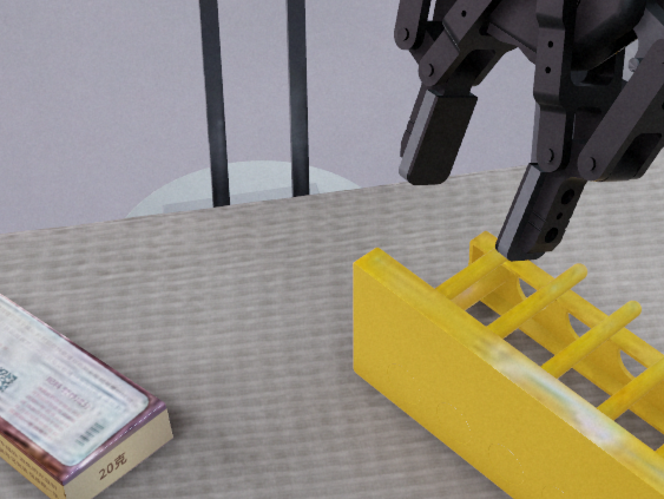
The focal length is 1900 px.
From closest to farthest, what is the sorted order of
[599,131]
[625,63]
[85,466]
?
1. [599,131]
2. [85,466]
3. [625,63]

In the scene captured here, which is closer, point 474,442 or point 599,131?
point 599,131

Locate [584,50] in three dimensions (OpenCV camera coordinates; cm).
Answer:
(8.8, -6.9, 65.8)

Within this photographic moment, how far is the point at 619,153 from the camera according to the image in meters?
0.65

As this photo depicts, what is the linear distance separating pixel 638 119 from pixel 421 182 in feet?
0.37

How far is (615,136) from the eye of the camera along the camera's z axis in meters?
0.65

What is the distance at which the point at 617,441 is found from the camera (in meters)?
0.74

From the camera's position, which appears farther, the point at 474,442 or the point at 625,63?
the point at 625,63

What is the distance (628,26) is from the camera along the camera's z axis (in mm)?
646

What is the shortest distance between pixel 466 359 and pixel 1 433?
0.655 ft

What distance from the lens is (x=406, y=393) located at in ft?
2.73

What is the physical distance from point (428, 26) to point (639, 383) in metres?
0.17

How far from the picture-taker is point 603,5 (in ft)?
2.13

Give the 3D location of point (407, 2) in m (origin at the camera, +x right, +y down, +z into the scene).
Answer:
(0.028, -0.093, 0.716)

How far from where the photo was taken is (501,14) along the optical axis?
0.68 meters

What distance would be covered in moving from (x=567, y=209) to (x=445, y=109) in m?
0.07

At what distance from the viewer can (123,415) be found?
0.81m
